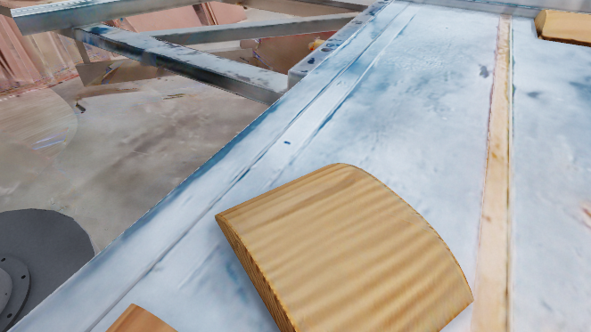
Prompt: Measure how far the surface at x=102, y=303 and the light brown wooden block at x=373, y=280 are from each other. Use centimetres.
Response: About 14.9 centimeters

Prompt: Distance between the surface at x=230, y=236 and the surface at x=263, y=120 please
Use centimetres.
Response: About 14.8 centimeters

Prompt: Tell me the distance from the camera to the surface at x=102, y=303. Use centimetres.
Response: About 15.7 centimeters

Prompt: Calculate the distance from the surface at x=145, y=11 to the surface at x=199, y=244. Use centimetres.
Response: About 71.6 centimeters

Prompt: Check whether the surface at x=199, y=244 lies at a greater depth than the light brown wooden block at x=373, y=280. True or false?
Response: True

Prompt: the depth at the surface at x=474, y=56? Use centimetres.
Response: About 45.4 centimeters

